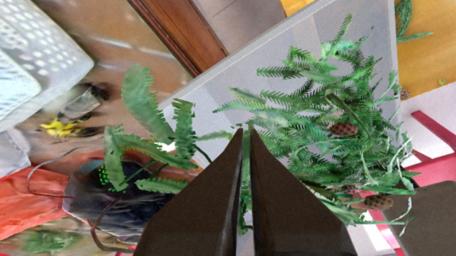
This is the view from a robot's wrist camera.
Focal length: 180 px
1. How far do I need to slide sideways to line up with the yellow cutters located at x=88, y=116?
Left 340 mm.
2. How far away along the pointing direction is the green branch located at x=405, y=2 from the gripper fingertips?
258 mm.
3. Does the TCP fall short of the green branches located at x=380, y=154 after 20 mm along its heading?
Yes.
